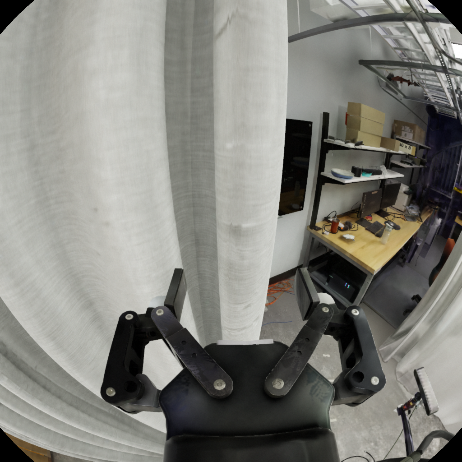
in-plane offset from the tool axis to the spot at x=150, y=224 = 81 mm left / 25 mm up
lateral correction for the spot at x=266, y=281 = right
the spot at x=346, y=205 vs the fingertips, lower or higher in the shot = higher
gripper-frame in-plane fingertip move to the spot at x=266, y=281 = 49 mm right / 121 mm down
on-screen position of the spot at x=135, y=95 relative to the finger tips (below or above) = above
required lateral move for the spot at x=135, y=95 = left
